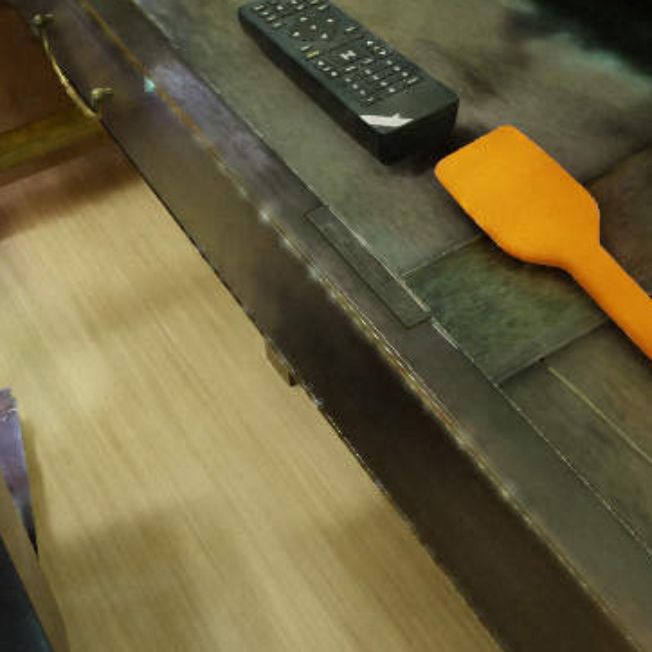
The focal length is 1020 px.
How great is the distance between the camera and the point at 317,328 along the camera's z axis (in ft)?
1.380

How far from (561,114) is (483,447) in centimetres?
28.9

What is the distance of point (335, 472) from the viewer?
4.011 feet

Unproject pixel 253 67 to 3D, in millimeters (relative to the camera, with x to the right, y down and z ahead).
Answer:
(-44, -157, 606)

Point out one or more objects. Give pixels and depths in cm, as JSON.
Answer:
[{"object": "spatula", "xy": [526, 181], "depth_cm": 50.4}, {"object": "remote control", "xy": [393, 105], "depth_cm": 53.8}]

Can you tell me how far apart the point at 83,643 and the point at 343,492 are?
1.066ft

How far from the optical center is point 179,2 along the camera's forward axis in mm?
654

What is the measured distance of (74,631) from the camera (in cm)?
110.4

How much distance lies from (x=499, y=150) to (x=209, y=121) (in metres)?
0.158

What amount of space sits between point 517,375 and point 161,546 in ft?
2.578

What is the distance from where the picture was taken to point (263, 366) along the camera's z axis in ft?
4.325

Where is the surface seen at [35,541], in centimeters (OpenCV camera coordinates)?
(-30.4, 22.2, 107.8)

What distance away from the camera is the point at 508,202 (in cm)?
49.6

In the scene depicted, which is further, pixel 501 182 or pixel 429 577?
pixel 429 577

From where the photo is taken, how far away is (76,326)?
136.0 centimetres

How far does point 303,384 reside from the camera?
47.3 cm

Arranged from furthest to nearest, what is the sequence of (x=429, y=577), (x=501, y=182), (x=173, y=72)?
(x=429, y=577), (x=501, y=182), (x=173, y=72)

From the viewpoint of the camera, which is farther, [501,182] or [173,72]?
[501,182]
